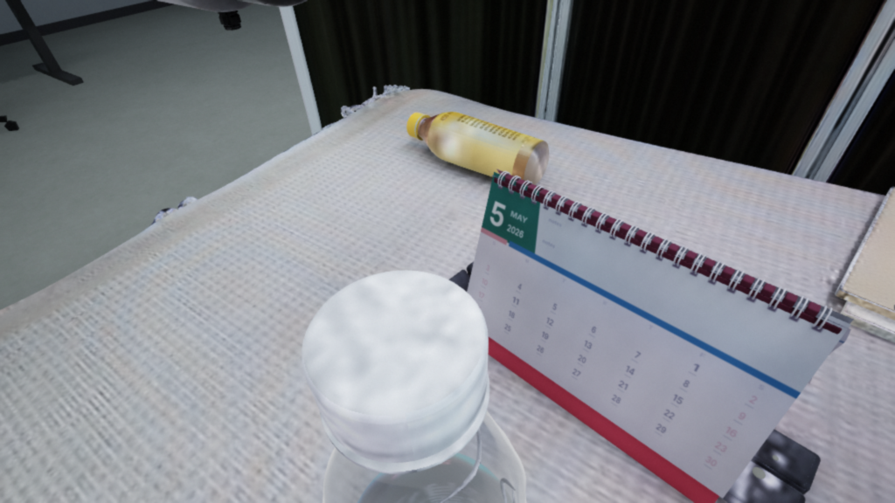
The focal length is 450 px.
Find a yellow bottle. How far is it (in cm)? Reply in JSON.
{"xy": [478, 155], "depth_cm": 52.2}
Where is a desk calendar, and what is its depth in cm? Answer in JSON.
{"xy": [572, 318], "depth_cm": 29.0}
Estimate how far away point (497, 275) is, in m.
0.32
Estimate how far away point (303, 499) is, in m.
0.28
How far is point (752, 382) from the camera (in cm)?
22.6
